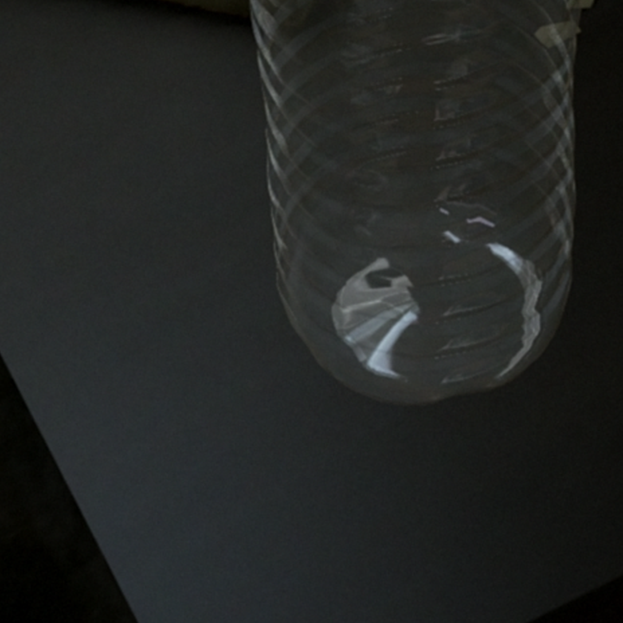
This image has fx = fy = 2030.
Prompt: camera to the surface at (144, 267) distance pls
Report lengths in mm. Spell it out.
Response: Four hundred fifty-three millimetres.

Prompt: Could you tell me how far apart the surface at (333, 469) and the surface at (144, 267) really are? Report lengths in mm. Spell it out.
Response: Seventy millimetres.

Prompt: How far does the camera sit from the surface at (173, 344)? Report lengths in mm. Spell it out.
Response: Four hundred thirty-eight millimetres.

Prompt: Compute the depth of the surface at (281, 430) in camera coordinates. Report lengths in mm. Spell it out.
Response: Four hundred twenty-two millimetres.

